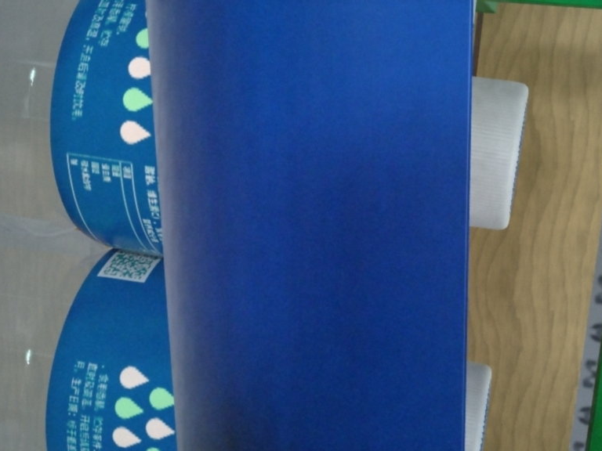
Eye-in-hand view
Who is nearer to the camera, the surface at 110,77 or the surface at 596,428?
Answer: the surface at 110,77
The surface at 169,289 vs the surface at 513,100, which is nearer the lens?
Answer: the surface at 169,289
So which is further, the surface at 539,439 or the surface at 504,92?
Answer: the surface at 539,439
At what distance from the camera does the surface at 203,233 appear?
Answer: 60 millimetres
